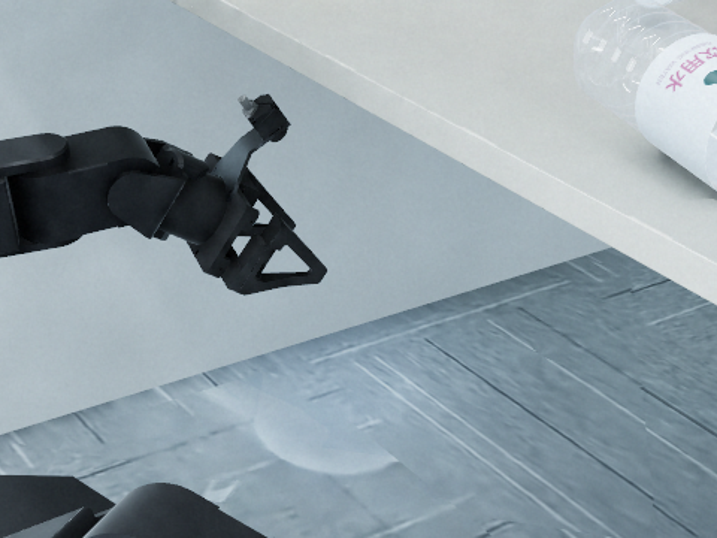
Give me the range from the camera to point (82, 456).
A) 0.27 m
B) 0.50 m
C) 1.68 m
D) 0.92 m
C) 1.68 m
Give me the range from the camera to the clear water bottle located at (705, 85).
A) 0.63 m
B) 0.33 m
A) 0.63 m
Give me the range from the camera to point (48, 242).
A) 1.07 m
B) 0.51 m
A) 1.07 m
Give me the range from the camera to point (277, 139).
A) 1.63 m
B) 2.36 m
C) 1.12 m
C) 1.12 m
Give me the range from the camera to point (548, 20).
A) 2.39 m
B) 1.70 m
C) 0.87 m
D) 1.21 m
C) 0.87 m
Give me the range from the camera to point (662, 378).
A) 4.09 m
B) 1.97 m
B) 1.97 m
How far apart are the clear water bottle located at (705, 85) and point (693, 381) in real space, point to point?
A) 2.92 m
B) 0.32 m
C) 1.39 m
D) 0.66 m
C) 1.39 m
